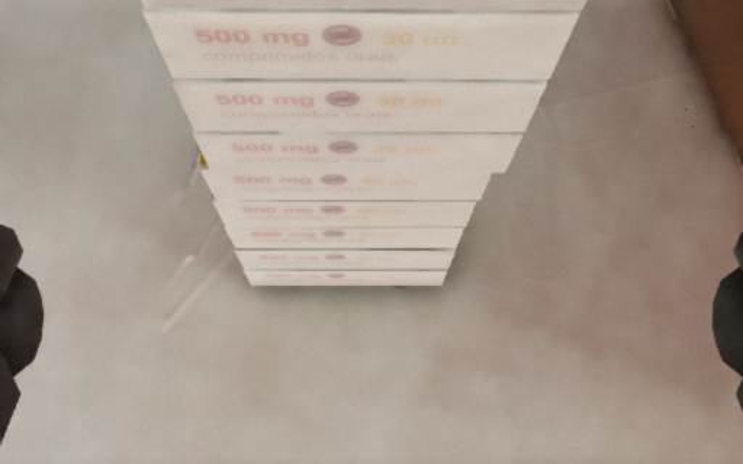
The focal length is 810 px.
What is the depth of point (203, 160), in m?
0.19
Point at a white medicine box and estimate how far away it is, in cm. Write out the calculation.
Pixel: (372, 147)
Endpoints: (200, 150), (513, 153)
Size in pixels = sqrt((513 - 200)^2 + (153 - 150)^2) = 313 px
Actual size ≈ 6.9 cm
Distance = focal length * actual size / size in pixels = 810 * 6.9 / 313 = 17.9 cm
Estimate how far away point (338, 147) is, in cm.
17.6
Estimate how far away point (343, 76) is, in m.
0.15
